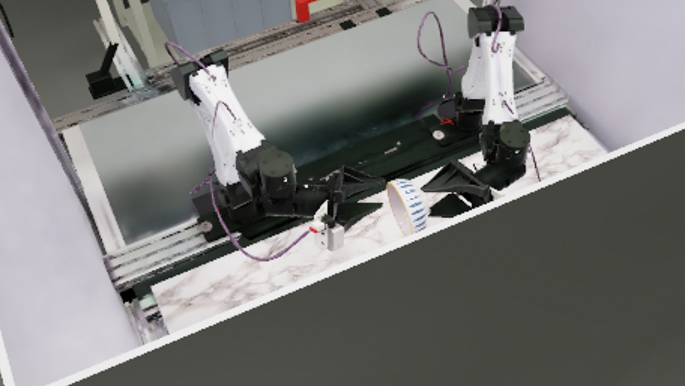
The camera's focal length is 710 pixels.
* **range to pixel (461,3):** 2.1 meters
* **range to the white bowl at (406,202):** 1.3 meters
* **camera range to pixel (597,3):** 1.6 meters
